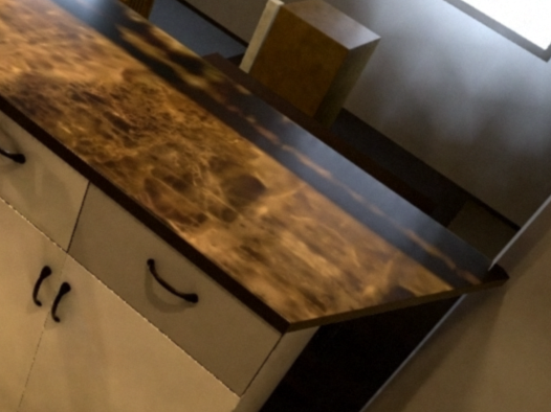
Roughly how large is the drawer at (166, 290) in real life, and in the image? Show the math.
True span ≈ 47.2 cm
Edges: (77, 219), (262, 366)
Span in the image = √((262 - 77)² + (366 - 219)²) = 236 px
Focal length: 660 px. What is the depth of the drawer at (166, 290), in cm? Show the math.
Depth = focal length · true span / span in the image = 660 · 47.2 / 236 = 132.0 cm
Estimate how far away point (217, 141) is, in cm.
149.4
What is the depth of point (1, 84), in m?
1.336
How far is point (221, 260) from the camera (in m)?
1.194
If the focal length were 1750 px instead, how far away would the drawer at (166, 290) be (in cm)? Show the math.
Depth = focal length · true span / span in the image = 1750 · 47.2 / 236 = 350.0 cm
